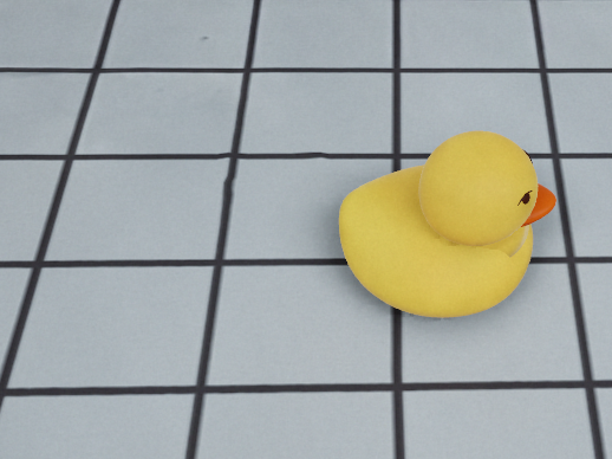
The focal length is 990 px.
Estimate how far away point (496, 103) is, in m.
0.307
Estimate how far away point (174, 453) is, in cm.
22.7
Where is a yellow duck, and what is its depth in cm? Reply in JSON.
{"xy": [467, 240], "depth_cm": 23.7}
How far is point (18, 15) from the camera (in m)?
0.327
